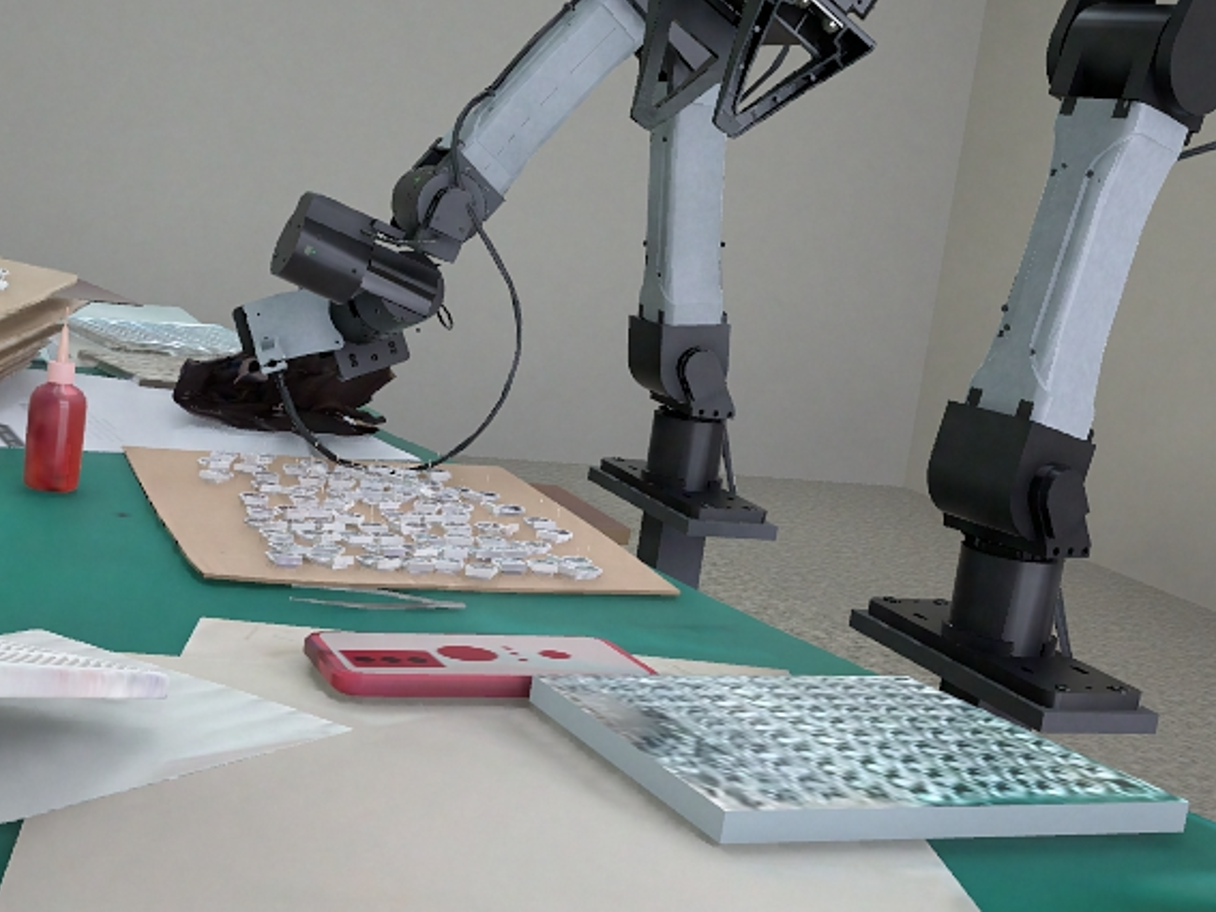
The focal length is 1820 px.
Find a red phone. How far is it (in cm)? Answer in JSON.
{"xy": [406, 664], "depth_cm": 85.1}
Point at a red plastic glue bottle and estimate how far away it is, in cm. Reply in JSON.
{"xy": [61, 402], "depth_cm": 124.0}
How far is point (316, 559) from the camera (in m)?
1.114
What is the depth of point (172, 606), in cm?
99.2
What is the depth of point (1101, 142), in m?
1.059
